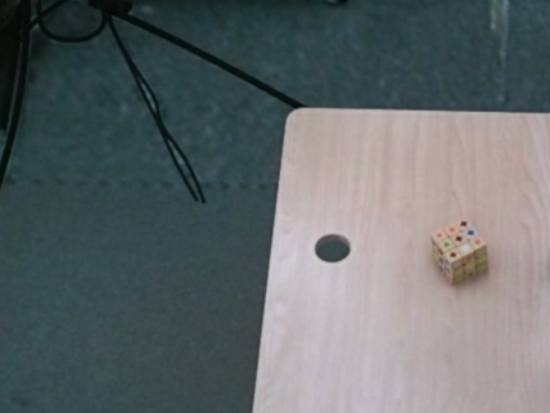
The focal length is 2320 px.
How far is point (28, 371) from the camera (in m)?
3.916
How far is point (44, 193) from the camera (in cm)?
415.1
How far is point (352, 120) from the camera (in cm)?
334.5
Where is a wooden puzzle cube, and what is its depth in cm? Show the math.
Pixel: (454, 246)
Edges: (446, 226), (471, 276)
Size in pixels = sqrt((471 - 446)^2 + (276 - 226)^2) = 56 px
Actual size ≈ 7.6 cm
Depth = focal length * actual size / size in pixels = 2320 * 7.6 / 56 = 314.9 cm
